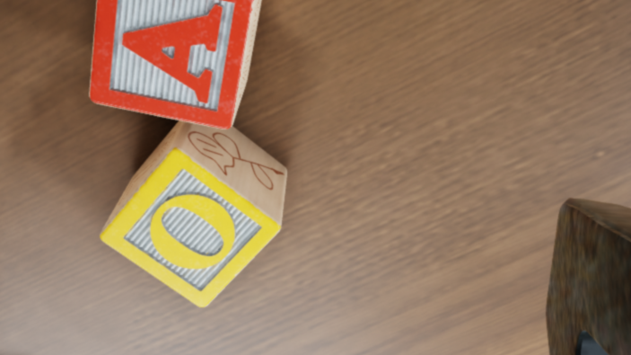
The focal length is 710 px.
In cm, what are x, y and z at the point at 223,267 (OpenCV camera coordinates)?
(-2.1, 2.0, 15.9)

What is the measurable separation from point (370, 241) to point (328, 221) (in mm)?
13

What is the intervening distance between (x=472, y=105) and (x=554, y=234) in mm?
44

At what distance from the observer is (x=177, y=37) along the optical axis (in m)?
0.14

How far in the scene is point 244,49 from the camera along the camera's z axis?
0.451 feet

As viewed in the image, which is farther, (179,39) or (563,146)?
(563,146)

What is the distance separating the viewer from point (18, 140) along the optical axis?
179 millimetres

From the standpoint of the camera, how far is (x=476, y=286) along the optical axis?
0.20 metres

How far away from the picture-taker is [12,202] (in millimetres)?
186

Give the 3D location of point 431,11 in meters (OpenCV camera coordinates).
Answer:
(0.027, -0.038, 0.164)

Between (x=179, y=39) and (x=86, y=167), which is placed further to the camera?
(x=86, y=167)

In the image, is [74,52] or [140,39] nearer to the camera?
[140,39]

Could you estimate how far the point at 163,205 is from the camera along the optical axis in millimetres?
152

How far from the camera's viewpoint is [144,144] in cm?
17.9

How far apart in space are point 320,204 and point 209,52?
6.1 centimetres

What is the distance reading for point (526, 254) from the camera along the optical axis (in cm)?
19.1

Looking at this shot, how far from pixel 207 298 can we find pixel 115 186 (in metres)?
0.04
